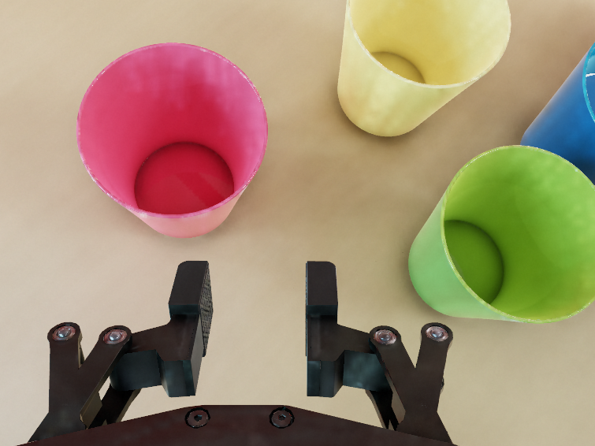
**In the actual world, the pinkish-red plastic cup at (205,150) is how far from the green plastic cup at (505,265) (mm)? Number only.**
171

**Along the viewing direction, how far away is the pinkish-red plastic cup at (205,150) (mm)? Number only.**
326

**depth of the green plastic cup at (505,265)
[mm] Number only.**
328

**Which sits closer to the camera, the surface at (158,206) or the surface at (539,42), in this frame?**
surface at (158,206)

